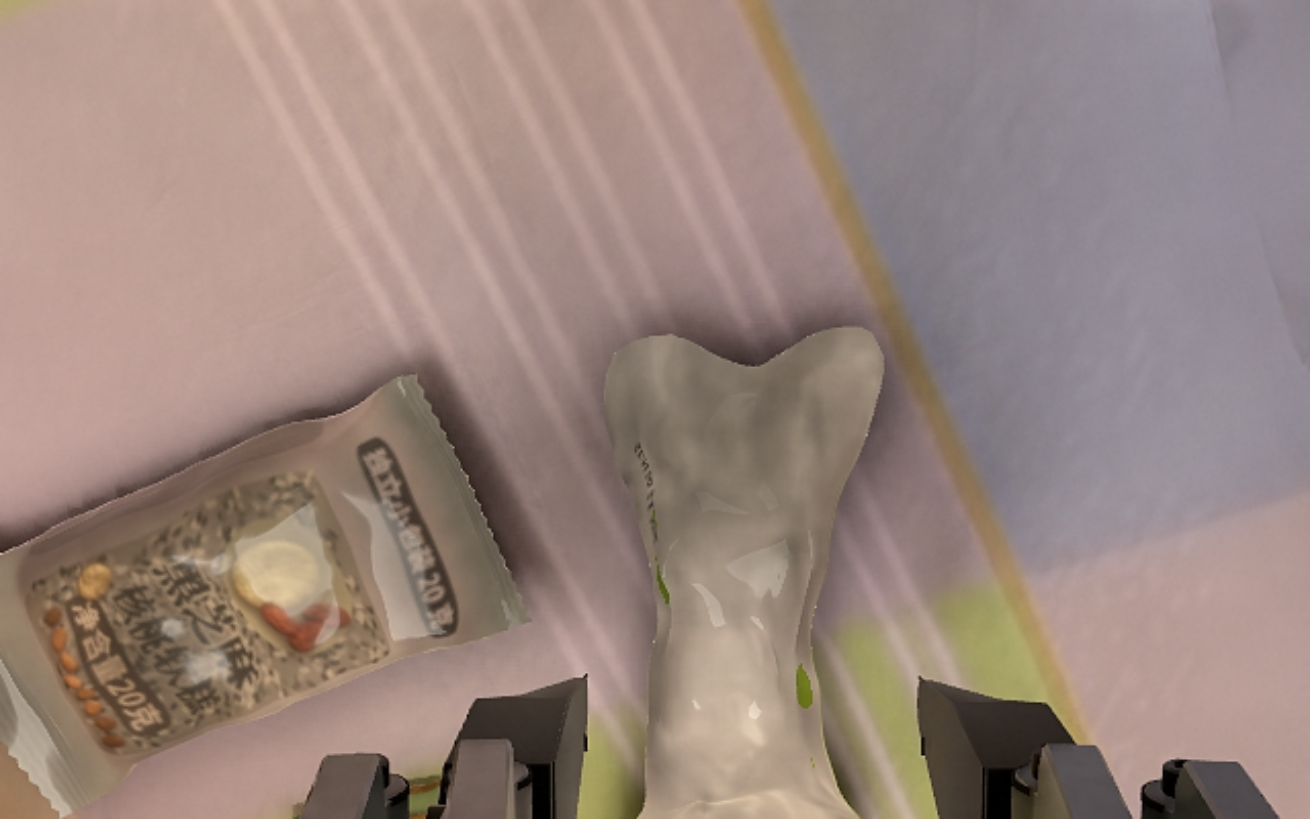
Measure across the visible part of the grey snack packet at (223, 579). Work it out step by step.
Physical size ≈ 4.0 cm
Edges: (179, 473), (278, 710)
Apparent size = √((278 − 179)² + (710 − 473)²) = 257 px
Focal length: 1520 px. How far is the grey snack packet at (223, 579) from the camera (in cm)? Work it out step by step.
Distance from the camera = focal length × physical size ÷ apparent size = 1520 × 4.0 ÷ 257 = 23.7 cm
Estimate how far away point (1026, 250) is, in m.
0.232
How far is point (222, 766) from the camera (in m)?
0.263
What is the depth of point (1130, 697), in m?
0.254
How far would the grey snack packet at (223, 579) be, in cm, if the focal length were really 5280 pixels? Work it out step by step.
Distance from the camera = focal length × physical size ÷ apparent size = 5280 × 4.0 ÷ 257 = 82.2 cm
